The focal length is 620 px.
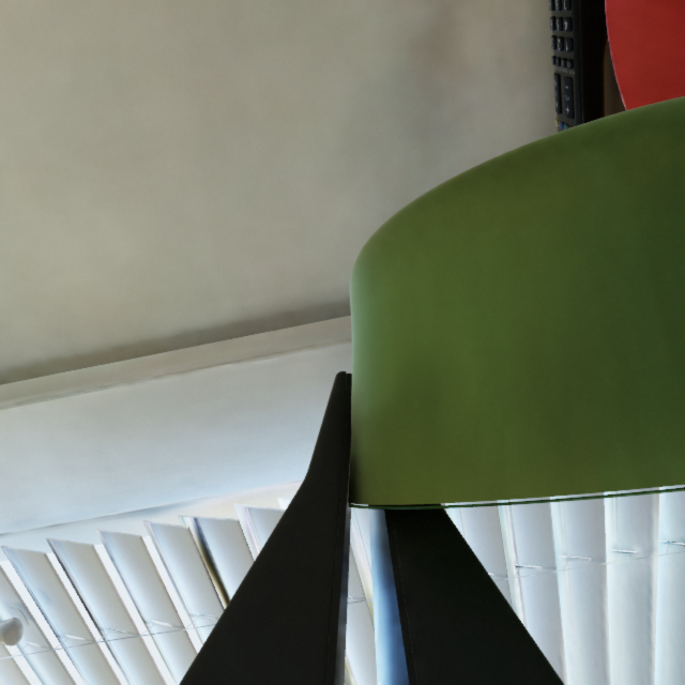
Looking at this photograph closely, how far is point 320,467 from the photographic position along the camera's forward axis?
102 millimetres

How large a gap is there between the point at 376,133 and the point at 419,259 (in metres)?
0.411

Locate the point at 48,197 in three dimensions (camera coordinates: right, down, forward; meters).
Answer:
(-0.234, -0.116, 0.496)

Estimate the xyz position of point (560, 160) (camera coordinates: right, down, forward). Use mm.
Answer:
(27, -23, 78)

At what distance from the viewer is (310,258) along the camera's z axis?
518mm

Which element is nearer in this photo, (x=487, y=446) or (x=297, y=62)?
(x=487, y=446)

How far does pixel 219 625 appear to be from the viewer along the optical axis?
80mm

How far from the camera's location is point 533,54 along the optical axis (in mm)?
450

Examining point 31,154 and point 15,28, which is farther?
point 31,154

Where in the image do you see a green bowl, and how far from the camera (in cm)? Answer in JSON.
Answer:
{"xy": [480, 390], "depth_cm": 7.8}

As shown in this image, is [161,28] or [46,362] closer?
[161,28]

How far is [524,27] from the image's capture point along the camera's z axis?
0.442 m

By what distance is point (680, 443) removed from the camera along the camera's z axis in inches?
2.48

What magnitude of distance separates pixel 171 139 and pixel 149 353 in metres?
0.189

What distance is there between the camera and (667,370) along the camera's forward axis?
0.066 metres

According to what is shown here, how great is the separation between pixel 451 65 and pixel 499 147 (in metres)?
0.071

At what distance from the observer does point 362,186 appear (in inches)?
19.36

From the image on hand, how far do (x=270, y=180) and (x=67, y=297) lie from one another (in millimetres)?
204
